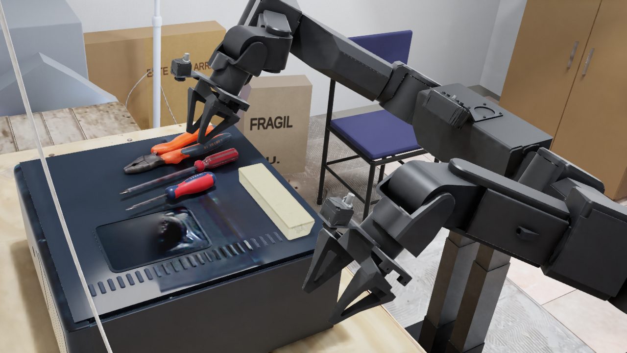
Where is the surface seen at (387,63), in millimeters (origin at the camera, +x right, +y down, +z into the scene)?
(161, -244, 1325)

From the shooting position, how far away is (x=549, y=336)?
7.925 feet

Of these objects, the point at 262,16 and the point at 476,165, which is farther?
the point at 262,16

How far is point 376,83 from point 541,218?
0.657 metres

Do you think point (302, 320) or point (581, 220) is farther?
point (302, 320)

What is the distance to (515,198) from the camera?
71.3cm

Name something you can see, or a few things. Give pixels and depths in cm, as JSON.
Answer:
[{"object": "chair", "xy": [370, 139], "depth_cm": 264.5}, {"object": "long beige block", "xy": [262, 191], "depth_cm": 99.0}, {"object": "thin cable", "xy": [13, 53], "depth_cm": 31.2}, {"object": "red handled long screwdriver", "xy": [200, 165], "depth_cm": 105.6}]

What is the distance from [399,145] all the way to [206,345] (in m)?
1.853

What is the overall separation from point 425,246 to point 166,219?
433 millimetres

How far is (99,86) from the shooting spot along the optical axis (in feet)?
8.881

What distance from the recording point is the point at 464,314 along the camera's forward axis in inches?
58.13

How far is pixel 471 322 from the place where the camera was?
4.797 ft

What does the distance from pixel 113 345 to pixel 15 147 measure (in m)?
1.269

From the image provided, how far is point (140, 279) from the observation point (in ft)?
2.724

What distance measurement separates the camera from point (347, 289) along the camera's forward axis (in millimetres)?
681

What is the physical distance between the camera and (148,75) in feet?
9.186

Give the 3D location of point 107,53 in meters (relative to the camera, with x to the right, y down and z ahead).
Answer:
(-0.897, -0.535, 2.649)

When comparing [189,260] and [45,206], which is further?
[45,206]
